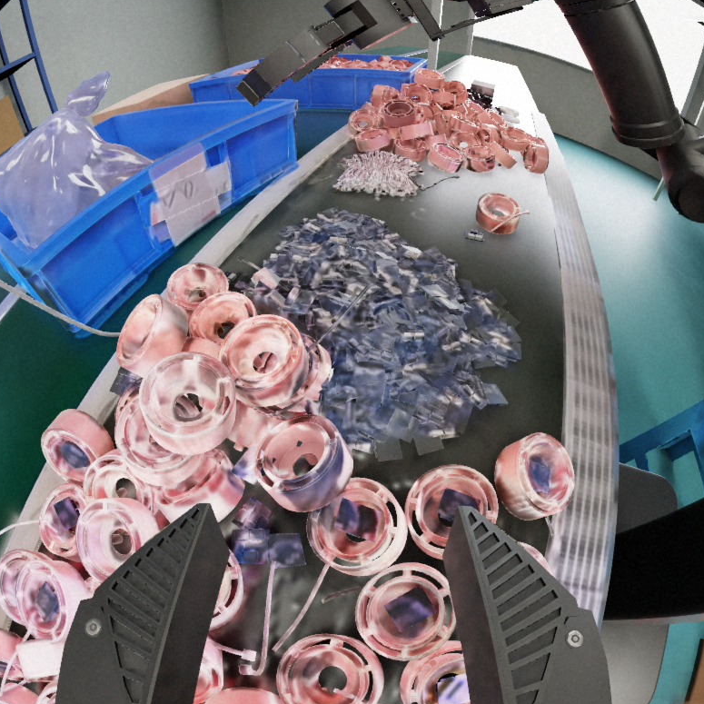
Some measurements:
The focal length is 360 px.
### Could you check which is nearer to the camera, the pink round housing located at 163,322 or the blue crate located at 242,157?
The pink round housing.

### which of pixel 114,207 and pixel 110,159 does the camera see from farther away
Pixel 110,159.

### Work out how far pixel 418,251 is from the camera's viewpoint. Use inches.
About 14.7 in.

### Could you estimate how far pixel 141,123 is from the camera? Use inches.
About 23.2 in.

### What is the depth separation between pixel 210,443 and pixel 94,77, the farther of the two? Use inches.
About 4.1 in.

